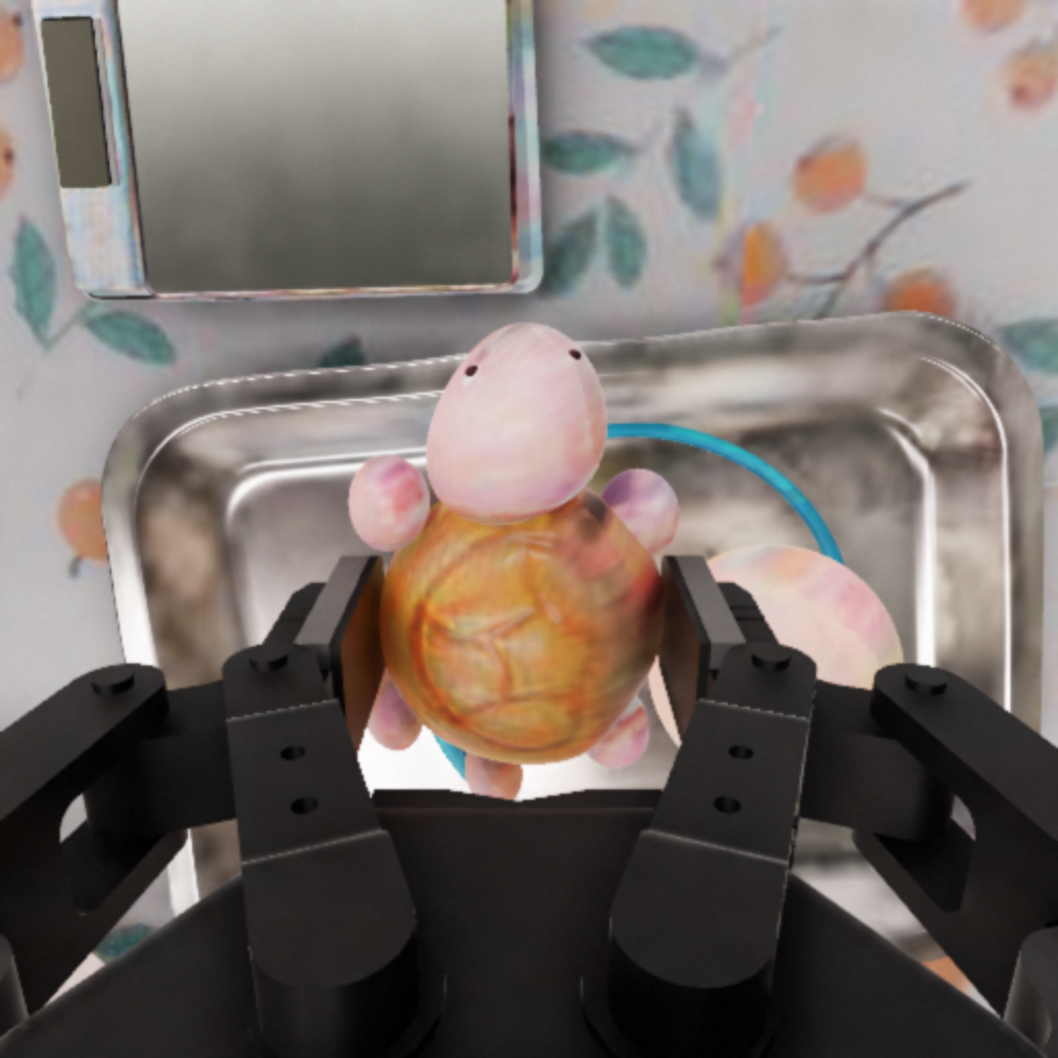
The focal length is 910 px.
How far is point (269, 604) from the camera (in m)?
0.268
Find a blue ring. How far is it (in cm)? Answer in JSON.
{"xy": [811, 519], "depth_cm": 25.5}
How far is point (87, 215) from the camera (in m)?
0.240
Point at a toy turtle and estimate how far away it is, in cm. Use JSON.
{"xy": [501, 614], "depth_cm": 14.3}
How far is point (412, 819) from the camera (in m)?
0.091
